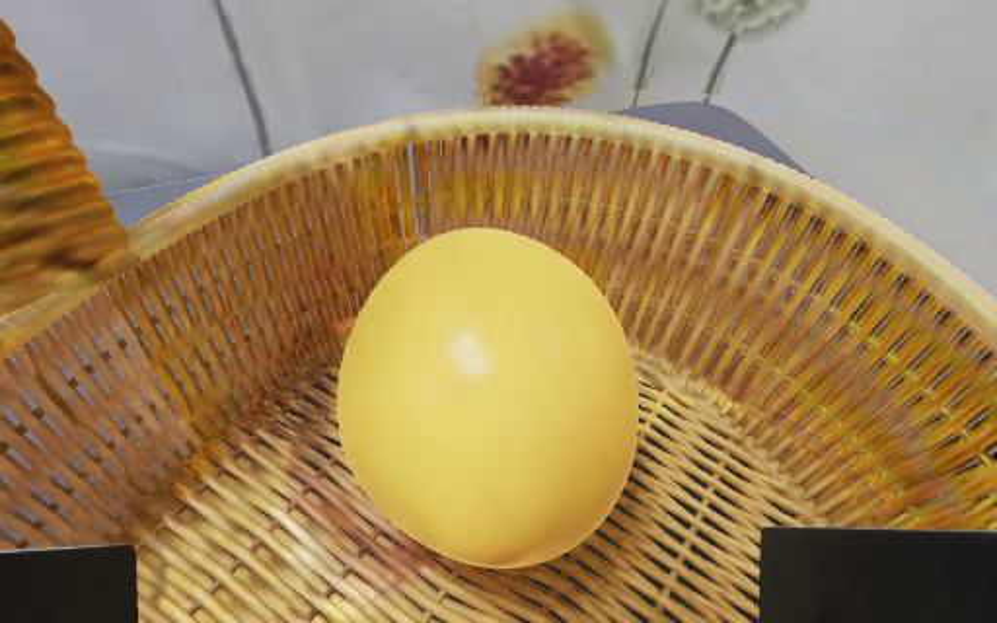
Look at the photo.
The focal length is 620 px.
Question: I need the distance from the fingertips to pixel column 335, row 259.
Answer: 5.1 inches

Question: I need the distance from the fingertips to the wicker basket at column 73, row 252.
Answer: 4.1 inches

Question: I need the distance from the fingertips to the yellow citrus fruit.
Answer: 1.8 inches

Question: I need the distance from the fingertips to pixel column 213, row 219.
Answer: 4.4 inches

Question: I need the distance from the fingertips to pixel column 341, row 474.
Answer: 4.3 inches

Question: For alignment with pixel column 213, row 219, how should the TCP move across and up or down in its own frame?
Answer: left by 2.5 inches / up by 2.3 inches

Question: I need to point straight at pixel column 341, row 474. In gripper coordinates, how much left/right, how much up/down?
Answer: left by 1.6 inches / down by 0.6 inches

